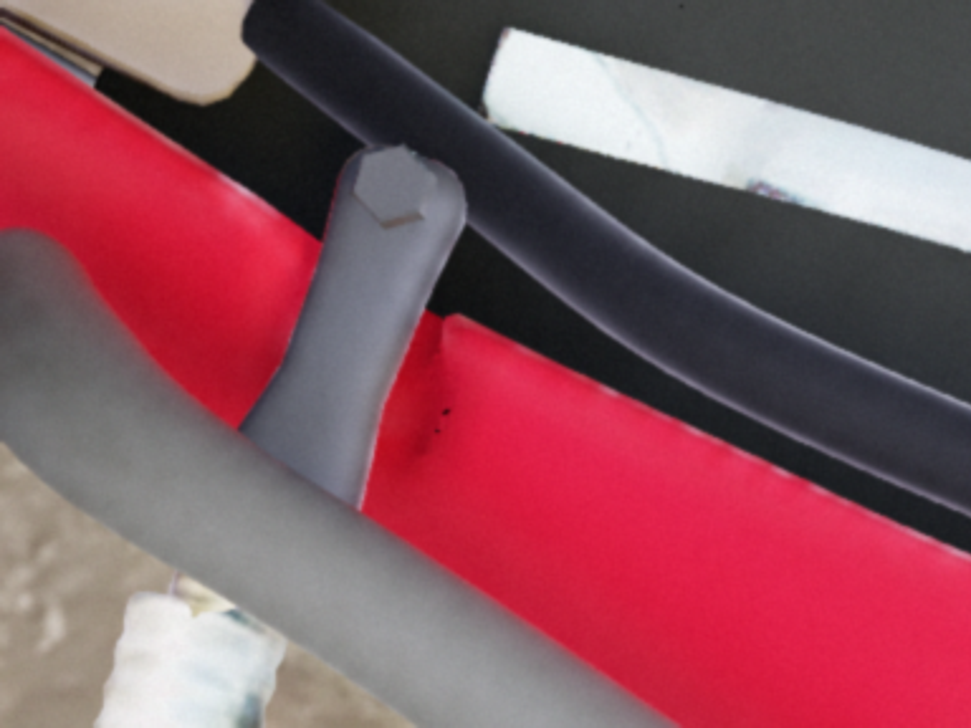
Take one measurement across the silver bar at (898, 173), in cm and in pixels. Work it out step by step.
True size ~ 1.2 cm
Edge pixels: (884, 226), (908, 141)
Apparent size = sqrt((908 - 884)**2 + (226 - 141)**2) = 88 px
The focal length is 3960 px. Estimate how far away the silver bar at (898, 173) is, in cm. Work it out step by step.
Depth = focal length * true size / apparent size = 3960 * 1.2 / 88 = 54.0 cm
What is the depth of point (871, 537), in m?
0.491
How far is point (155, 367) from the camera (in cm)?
54.4
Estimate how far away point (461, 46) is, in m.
0.563
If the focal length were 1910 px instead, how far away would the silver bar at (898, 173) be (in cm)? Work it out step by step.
Depth = focal length * true size / apparent size = 1910 * 1.2 / 88 = 26.0 cm
